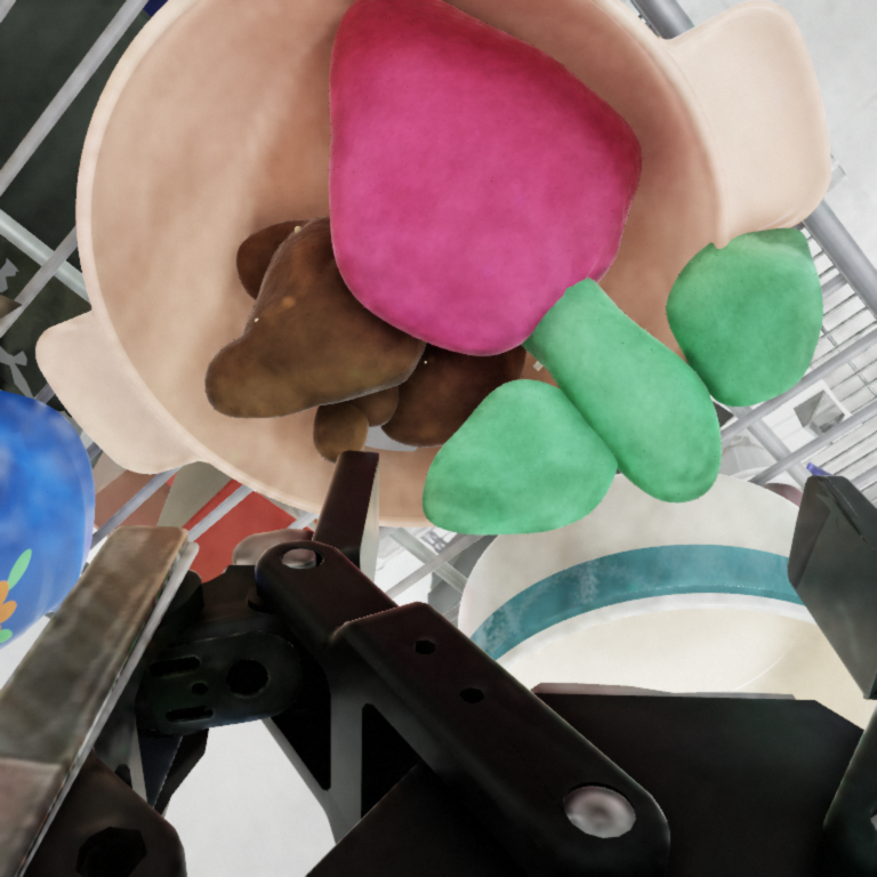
(1) Looking down the gripper's axis, how far ahead of the tips is the surface at x=185, y=373 in centimeters?
Solution: About 2.7 cm.
(2) how far left or right do the fingers have to go to be in line with the surface at x=598, y=606
I need it in centimeters.
Solution: 1.0 cm right.
(3) For alignment with the surface at x=185, y=373, how should the TCP move across and up or down in its own frame in centimeters?
Solution: 8.4 cm left, 1.4 cm up.
(4) Is the target, the surface at x=372, y=135, left or right of where the fingers are?
Solution: Left.
(5) How far in front of the tool tip does the surface at x=598, y=606 sit along the approach axis, ignoring sideways offset in centimeters?
Solution: About 2.1 cm.
(6) Along the gripper's pointing direction, how far is the fingertip plane from the surface at x=372, y=135 in centimeters?
Solution: About 1.0 cm.
